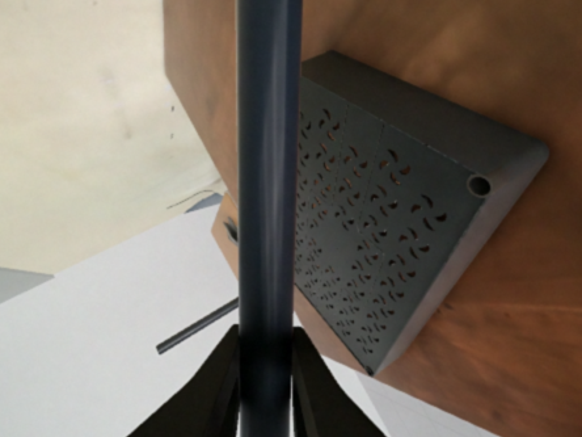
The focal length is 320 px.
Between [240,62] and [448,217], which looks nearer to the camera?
[240,62]

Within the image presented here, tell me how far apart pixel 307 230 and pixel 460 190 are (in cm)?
24.7

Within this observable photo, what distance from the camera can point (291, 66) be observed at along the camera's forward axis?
7.4 cm

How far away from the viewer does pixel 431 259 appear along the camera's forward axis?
292mm

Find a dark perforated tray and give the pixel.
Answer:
(447,142)

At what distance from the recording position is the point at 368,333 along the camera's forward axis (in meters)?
0.454

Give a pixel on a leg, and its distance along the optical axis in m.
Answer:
(275,40), 0.070 m

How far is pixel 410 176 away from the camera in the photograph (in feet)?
0.878

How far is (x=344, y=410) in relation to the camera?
6.4 cm

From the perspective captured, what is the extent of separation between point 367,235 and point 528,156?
154 mm

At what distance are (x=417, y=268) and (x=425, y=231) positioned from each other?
0.046m

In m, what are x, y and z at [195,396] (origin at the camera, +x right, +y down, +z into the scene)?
(-0.019, 0.035, 0.064)

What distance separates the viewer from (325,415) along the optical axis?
0.204 ft

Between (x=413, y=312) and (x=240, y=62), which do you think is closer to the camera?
(x=240, y=62)

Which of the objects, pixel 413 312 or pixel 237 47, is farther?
pixel 413 312

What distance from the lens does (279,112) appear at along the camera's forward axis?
75 mm

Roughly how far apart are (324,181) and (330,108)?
0.090m

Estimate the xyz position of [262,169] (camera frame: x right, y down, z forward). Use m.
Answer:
(-0.007, -0.012, 0.077)

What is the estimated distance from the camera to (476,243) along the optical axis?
29.3 cm
